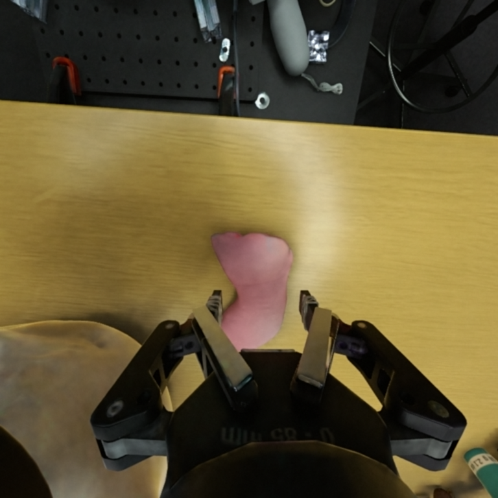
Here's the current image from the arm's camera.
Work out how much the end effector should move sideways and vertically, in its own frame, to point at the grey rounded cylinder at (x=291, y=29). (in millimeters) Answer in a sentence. To center the grey rounded cylinder at (x=291, y=29) on the tool axis, the gripper moves 41 mm to the right and 283 mm up.
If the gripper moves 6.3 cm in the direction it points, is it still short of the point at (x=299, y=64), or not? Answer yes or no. Yes
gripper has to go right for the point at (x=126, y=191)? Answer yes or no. No
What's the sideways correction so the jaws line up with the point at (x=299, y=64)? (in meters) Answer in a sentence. With respect to the gripper tips, the lateral displacement of the point at (x=299, y=64) is 0.056 m to the right.
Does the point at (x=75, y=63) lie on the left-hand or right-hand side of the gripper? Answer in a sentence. For alignment with the point at (x=75, y=63), the direction of travel is left.
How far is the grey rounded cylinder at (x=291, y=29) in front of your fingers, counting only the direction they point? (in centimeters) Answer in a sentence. In the pointing direction, the distance still to close between the jaws and the grey rounded cylinder at (x=291, y=29) is 13.6 cm.
